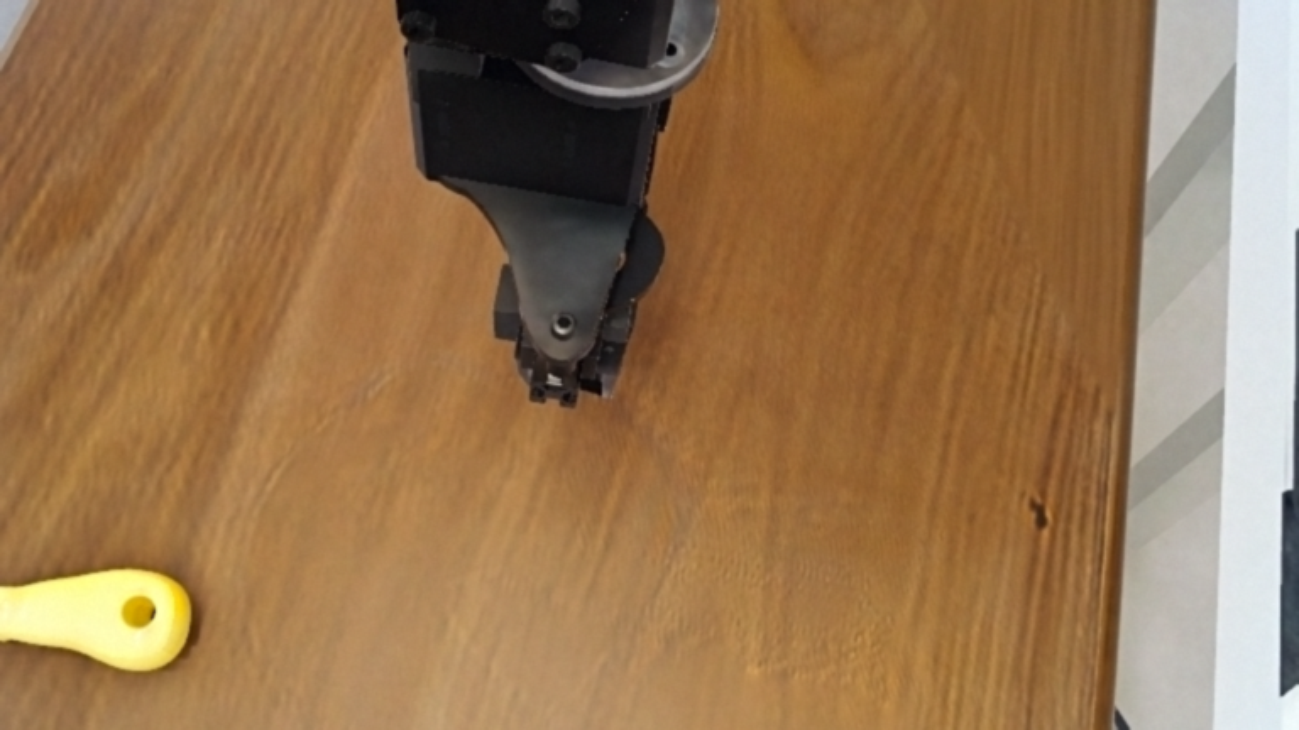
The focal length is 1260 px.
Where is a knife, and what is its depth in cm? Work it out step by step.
Position in the image: (105, 599)
Endpoints: (95, 573), (95, 658)
Size in pixels = 658 - 573 = 85 px
Physical size ≈ 2.2 cm
Depth = focal length × physical size / size in pixels = 1260 × 2.2 / 85 = 32.6 cm
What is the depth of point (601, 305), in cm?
25.1
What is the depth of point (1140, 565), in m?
1.092
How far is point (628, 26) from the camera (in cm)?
20.9
